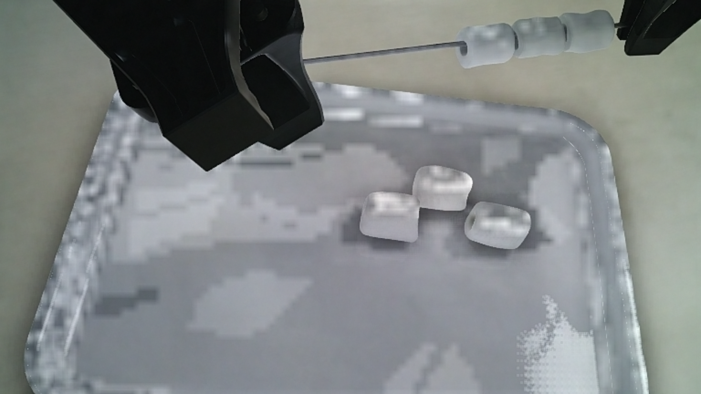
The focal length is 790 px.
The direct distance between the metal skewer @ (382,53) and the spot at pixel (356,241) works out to 8.8cm.
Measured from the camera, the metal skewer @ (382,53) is 36.4cm away.
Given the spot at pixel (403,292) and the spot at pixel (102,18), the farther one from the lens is the spot at pixel (403,292).
